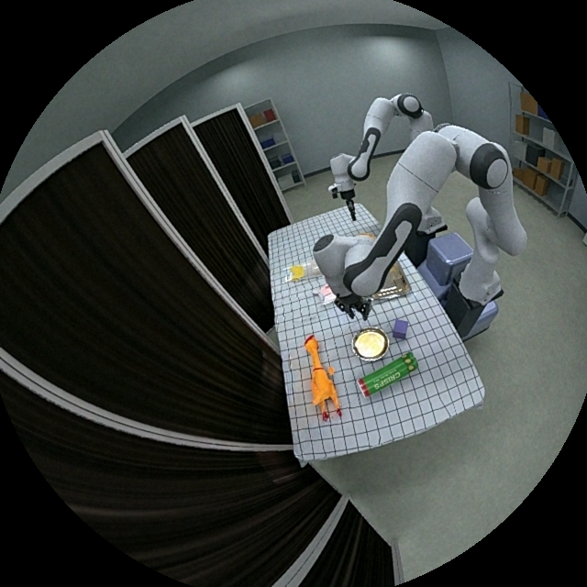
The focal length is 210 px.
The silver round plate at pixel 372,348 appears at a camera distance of 744 mm.
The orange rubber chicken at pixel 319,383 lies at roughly 672 mm from the camera.
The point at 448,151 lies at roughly 265 mm from the camera.
